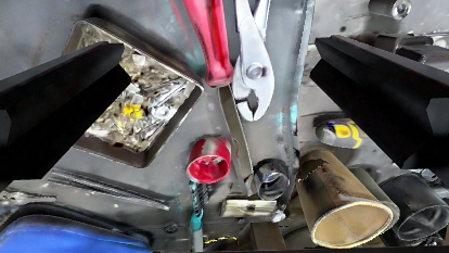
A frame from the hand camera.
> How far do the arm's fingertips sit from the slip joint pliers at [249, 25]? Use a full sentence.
The slip joint pliers at [249, 25] are located 5 cm from the end effector's fingertips.
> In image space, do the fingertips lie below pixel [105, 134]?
No.
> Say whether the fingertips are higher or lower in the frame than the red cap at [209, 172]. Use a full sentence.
The fingertips are higher in the frame.
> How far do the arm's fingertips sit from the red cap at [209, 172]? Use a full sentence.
The red cap at [209, 172] is located 15 cm from the end effector's fingertips.
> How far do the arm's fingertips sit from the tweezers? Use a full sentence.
The tweezers are located 21 cm from the end effector's fingertips.
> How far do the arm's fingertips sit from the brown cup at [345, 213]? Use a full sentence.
The brown cup at [345, 213] is located 23 cm from the end effector's fingertips.
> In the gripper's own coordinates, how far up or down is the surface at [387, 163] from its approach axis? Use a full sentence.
For the arm to point straight at the surface at [387, 163], its up/down shift in the gripper's own frame is 17 cm down.
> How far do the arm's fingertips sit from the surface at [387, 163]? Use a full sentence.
The surface at [387, 163] is located 28 cm from the end effector's fingertips.
